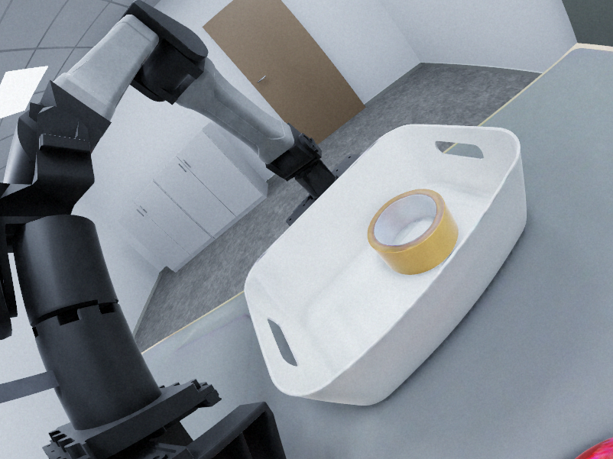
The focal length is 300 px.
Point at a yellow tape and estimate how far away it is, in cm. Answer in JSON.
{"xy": [423, 250], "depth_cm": 27.0}
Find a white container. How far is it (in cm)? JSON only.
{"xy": [313, 286], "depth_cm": 36.2}
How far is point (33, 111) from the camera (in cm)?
11.1
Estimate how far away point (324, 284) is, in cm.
36.6
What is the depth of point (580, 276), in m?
0.166
